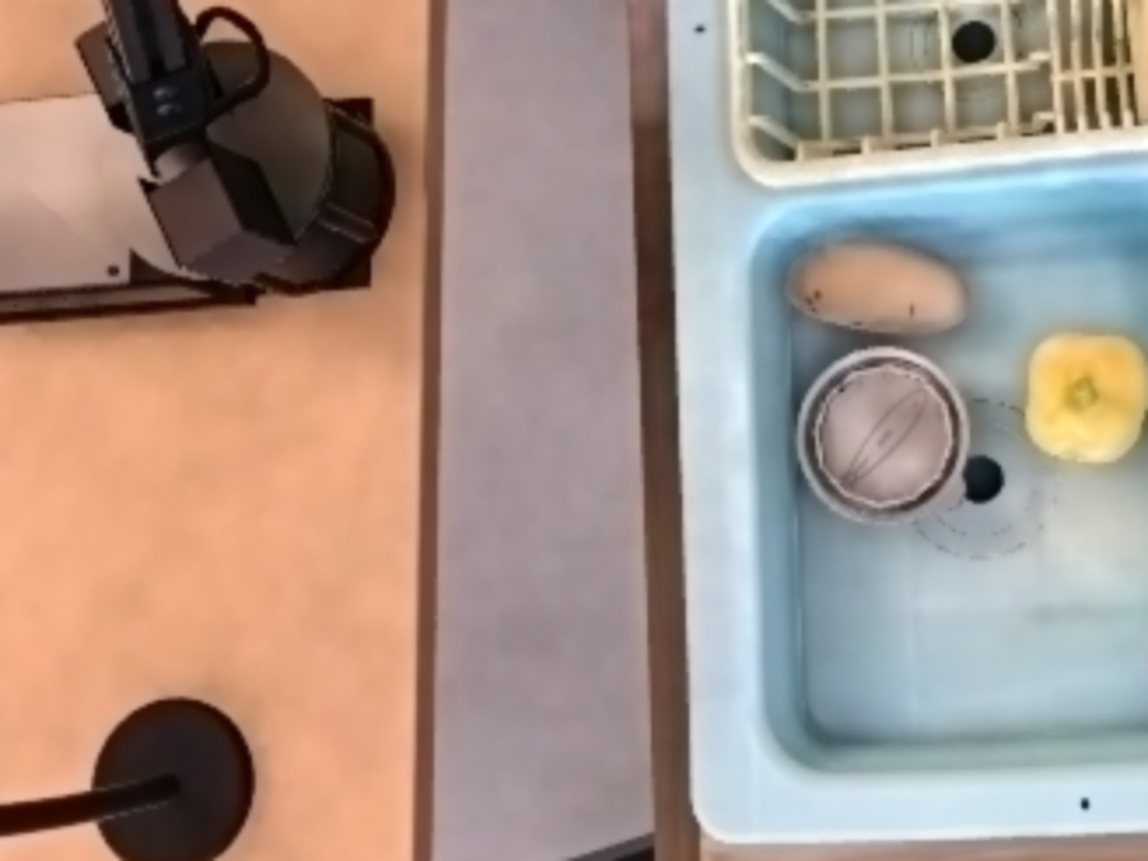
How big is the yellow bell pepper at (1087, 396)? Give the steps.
True size ≈ 4.5 cm
Endpoints: (1082, 461), (1092, 336)
Apparent size = √((1092 - 1082)² + (461 - 336)²) = 125 px
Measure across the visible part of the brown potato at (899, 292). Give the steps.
True size ≈ 7.1 cm
Endpoints: (791, 265), (968, 310)
Apparent size = √((968 - 791)² + (310 - 265)²) = 183 px
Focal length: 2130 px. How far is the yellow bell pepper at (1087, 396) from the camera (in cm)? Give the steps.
Distance from the camera = focal length · true size / apparent size = 2130 · 4.5 / 125 = 76.7 cm
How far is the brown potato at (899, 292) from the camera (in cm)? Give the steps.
Distance from the camera = focal length · true size / apparent size = 2130 · 7.1 / 183 = 82.6 cm
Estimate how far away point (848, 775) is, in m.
0.753
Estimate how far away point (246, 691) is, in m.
0.904
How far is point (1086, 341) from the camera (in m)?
0.767
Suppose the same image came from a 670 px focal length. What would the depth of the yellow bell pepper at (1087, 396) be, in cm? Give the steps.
Distance from the camera = focal length · true size / apparent size = 670 · 4.5 / 125 = 24.1 cm
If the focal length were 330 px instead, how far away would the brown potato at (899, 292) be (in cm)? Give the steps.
Distance from the camera = focal length · true size / apparent size = 330 · 7.1 / 183 = 12.8 cm
